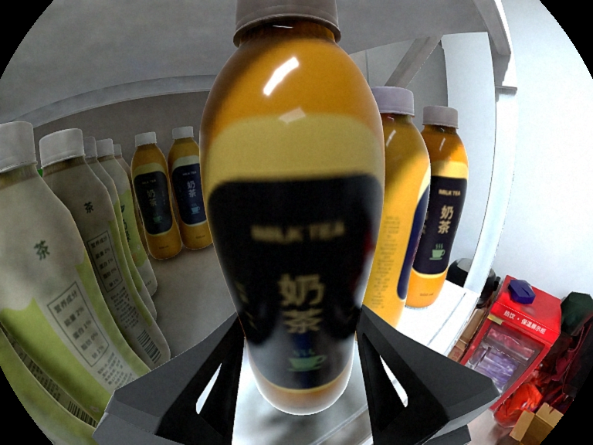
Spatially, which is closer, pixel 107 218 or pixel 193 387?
pixel 193 387

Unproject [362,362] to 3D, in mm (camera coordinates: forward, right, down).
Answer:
(90, 31, 66)

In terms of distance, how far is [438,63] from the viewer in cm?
92.3

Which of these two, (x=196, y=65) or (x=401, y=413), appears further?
(x=196, y=65)

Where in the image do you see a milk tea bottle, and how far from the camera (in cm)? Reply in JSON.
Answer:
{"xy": [303, 224], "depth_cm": 5.6}

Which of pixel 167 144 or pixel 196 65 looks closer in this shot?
pixel 196 65

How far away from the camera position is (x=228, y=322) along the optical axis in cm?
9.1

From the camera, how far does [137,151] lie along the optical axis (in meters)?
0.294

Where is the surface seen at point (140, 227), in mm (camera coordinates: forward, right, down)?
(349, -285, 9)

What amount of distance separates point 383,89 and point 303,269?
133 millimetres

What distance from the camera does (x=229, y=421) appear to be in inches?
2.73

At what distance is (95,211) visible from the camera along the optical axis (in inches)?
4.07

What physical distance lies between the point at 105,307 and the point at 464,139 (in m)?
1.609

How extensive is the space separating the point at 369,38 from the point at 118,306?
0.414m

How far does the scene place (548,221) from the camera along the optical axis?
2.290ft

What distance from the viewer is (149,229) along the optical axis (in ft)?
1.094

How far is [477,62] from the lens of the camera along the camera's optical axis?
80.0cm

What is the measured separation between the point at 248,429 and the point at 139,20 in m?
0.386
